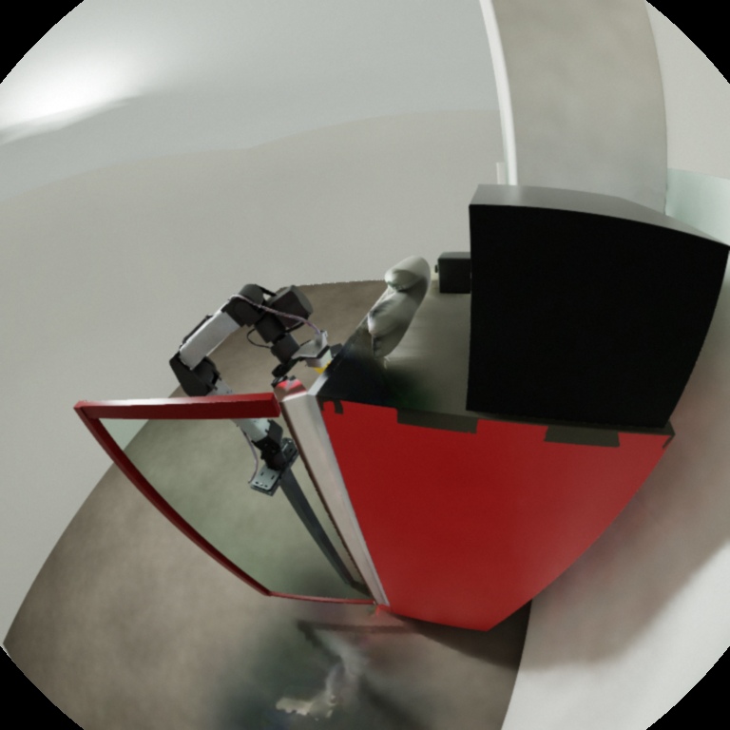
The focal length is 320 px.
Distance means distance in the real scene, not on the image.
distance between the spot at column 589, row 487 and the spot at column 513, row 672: 1.56 m
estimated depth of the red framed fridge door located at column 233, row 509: 0.73 m
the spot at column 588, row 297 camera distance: 0.26 m
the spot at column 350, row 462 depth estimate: 0.55 m
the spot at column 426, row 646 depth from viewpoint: 1.19 m
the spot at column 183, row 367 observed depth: 0.65 m
